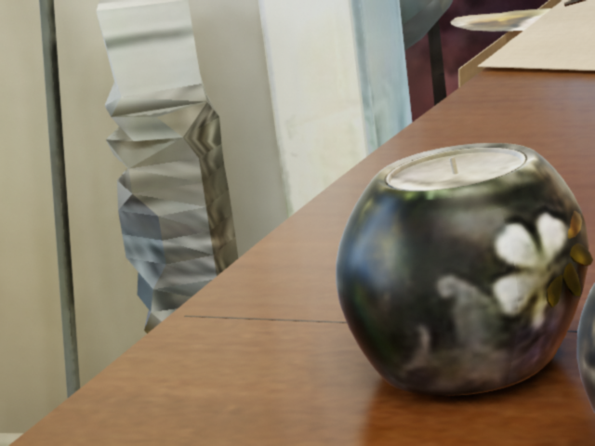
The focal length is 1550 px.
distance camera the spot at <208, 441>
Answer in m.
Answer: 0.384 m
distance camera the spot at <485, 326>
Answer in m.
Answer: 0.375 m
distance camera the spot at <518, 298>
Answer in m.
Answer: 0.375 m
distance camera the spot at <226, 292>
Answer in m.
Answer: 0.492 m
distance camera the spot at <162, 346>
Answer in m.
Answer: 0.452 m
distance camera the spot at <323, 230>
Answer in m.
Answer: 0.544 m
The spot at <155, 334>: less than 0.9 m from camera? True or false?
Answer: true
